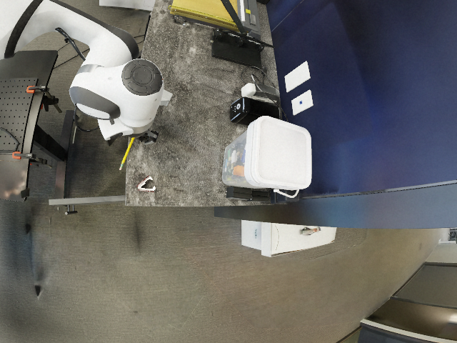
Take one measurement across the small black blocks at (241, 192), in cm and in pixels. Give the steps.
True size ≈ 9.1 cm
Opposite edges: (225, 191), (252, 194)
Size in the image = sqrt((252 - 225)^2 + (194 - 191)^2) = 27 px
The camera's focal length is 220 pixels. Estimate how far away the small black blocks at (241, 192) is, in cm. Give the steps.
Distance = focal length * true size / size in the image = 220 * 9.1 / 27 = 74.1 cm
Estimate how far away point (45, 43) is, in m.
1.182
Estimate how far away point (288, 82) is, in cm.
88.6
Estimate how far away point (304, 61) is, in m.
0.796
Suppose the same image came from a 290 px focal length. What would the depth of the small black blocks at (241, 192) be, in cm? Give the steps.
Distance = focal length * true size / size in the image = 290 * 9.1 / 27 = 97.7 cm
